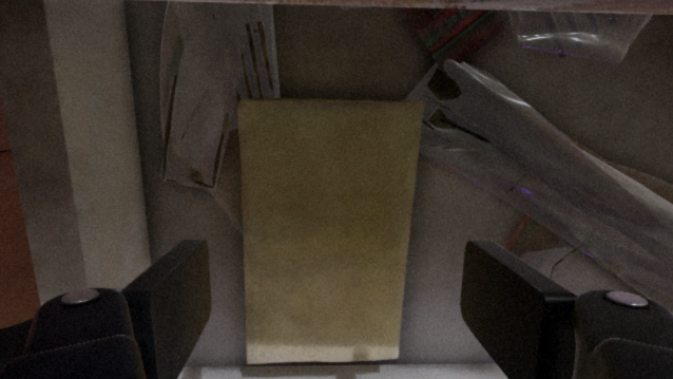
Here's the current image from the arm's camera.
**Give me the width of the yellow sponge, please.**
roughly 6.7 centimeters

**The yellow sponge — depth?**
16.0 centimeters, roughly.

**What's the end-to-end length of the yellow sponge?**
That's around 11.3 centimeters.

